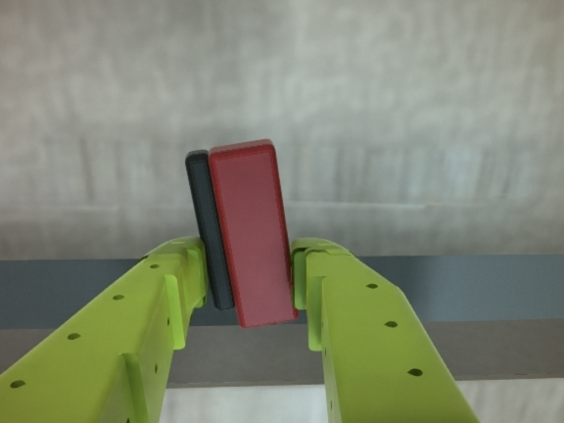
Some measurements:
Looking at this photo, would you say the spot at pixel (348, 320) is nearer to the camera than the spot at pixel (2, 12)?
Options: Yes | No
Yes
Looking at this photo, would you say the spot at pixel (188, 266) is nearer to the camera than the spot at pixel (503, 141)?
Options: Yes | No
Yes
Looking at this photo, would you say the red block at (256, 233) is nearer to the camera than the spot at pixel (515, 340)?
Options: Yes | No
Yes
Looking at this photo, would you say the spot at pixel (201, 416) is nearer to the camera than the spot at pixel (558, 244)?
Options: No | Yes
Yes
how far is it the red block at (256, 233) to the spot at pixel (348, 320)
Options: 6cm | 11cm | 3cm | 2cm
3cm
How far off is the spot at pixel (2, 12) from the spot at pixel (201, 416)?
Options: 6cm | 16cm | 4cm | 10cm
10cm
